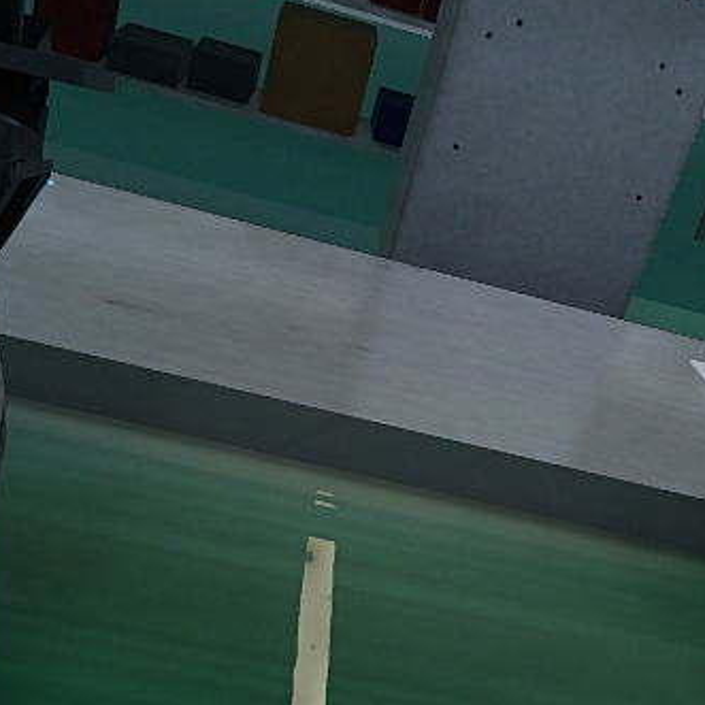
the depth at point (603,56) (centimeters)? 78.3 centimetres
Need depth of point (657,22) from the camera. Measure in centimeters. 77.3 centimetres
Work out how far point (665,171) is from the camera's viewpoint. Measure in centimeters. 81.2 centimetres
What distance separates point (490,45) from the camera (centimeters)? 78.2 centimetres
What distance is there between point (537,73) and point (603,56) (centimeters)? 4.5 centimetres
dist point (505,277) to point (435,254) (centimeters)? 5.5 centimetres
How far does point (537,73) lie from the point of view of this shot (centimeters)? 78.8 centimetres
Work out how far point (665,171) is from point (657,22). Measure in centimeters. 10.1 centimetres
